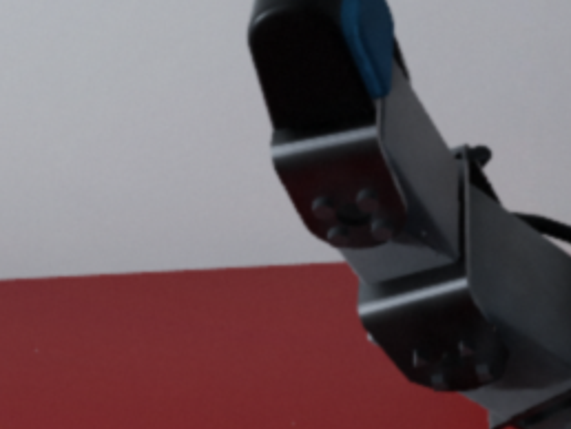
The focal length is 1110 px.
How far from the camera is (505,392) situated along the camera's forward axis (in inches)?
9.25

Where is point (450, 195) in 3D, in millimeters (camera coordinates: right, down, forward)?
(32, -4, 215)

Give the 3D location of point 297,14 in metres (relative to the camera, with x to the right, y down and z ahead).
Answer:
(0.002, -0.031, 0.170)

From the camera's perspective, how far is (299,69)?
0.585 ft

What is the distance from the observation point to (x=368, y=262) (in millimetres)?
211

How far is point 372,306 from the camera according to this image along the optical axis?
214mm

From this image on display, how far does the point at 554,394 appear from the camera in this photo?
23.5 cm

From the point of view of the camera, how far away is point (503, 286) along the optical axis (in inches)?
8.80

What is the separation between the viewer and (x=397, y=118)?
0.651 ft

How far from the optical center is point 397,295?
0.212m

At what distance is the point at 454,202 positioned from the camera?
0.216m

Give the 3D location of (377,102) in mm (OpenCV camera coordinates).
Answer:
(16, -19, 186)

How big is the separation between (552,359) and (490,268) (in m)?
0.023
